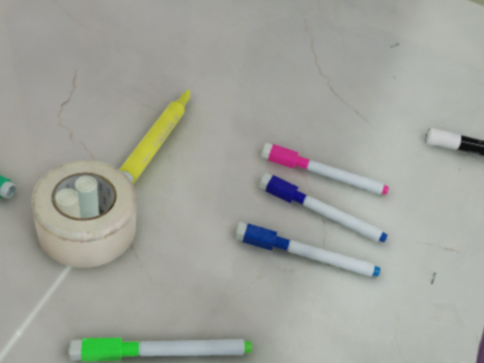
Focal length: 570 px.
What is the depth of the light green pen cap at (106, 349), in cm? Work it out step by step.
Physical span ≈ 4.2 cm
Edge pixels: (68, 349), (138, 349)
Apparent span = 138 − 68 = 70 px
Depth = focal length × physical span ÷ apparent span = 570 × 4.2 ÷ 70 = 34.2 cm
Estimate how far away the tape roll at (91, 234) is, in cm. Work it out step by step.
Physical span ≈ 7.7 cm
Edge pixels: (83, 160), (83, 267)
Apparent span = 267 − 160 = 107 px
Depth = focal length × physical span ÷ apparent span = 570 × 7.7 ÷ 107 = 41.0 cm
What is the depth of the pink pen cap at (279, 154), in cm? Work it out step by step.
Physical span ≈ 4.1 cm
Edge pixels: (262, 149), (307, 164)
Apparent span = √((307 − 262)² + (164 − 149)²) = 47 px
Depth = focal length × physical span ÷ apparent span = 570 × 4.1 ÷ 47 = 49.7 cm
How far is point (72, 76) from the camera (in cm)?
52.3
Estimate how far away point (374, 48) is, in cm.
64.7
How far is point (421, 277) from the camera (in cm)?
45.7
